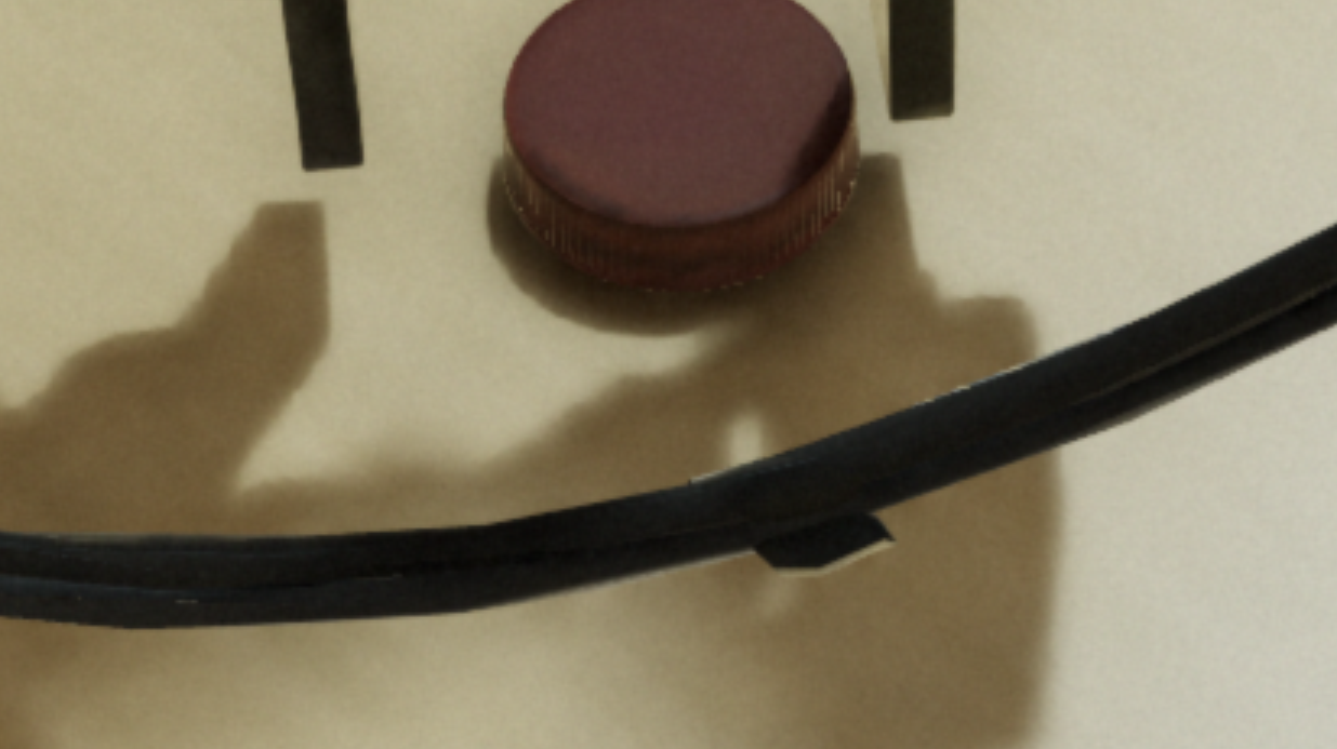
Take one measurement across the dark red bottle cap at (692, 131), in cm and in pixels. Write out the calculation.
Physical size ≈ 4.0 cm
Endpoints: (503, 131), (859, 131)
Apparent size = 859 - 503 = 356 px
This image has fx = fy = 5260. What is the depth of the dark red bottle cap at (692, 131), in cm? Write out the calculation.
Depth = focal length · physical size / apparent size = 5260 · 4.0 / 356 = 59.1 cm
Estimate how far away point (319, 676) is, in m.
0.554
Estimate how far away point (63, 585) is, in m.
0.457
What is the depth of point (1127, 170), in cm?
60.2
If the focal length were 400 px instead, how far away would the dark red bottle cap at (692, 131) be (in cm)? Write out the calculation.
Depth = focal length · physical size / apparent size = 400 · 4.0 / 356 = 4.5 cm
